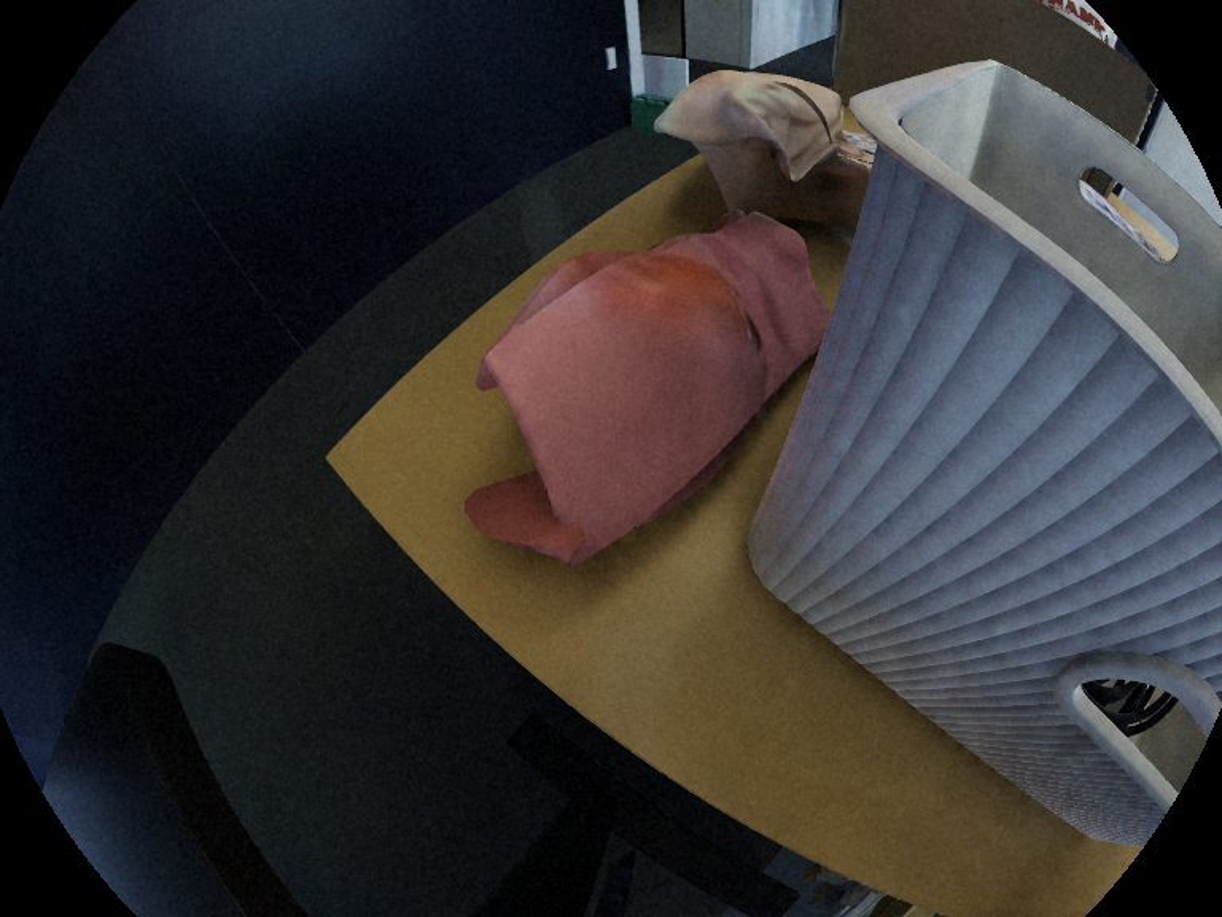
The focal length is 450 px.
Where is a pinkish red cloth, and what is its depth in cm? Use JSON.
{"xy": [608, 343], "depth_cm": 14.0}
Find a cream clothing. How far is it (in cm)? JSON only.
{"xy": [777, 166], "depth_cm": 20.7}
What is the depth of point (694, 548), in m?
0.179
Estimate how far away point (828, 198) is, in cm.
24.7
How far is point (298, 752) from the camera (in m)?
0.785
